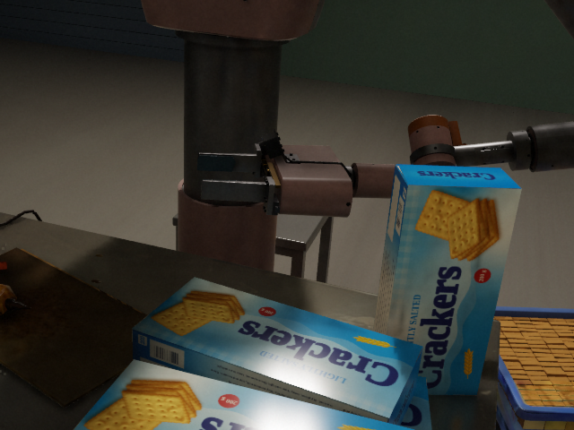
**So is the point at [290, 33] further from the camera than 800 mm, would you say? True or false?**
true

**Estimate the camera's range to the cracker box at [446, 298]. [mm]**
Around 699 mm.

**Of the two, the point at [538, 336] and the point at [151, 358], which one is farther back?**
My answer is the point at [538, 336].

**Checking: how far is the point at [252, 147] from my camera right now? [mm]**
It's 1107 mm away.

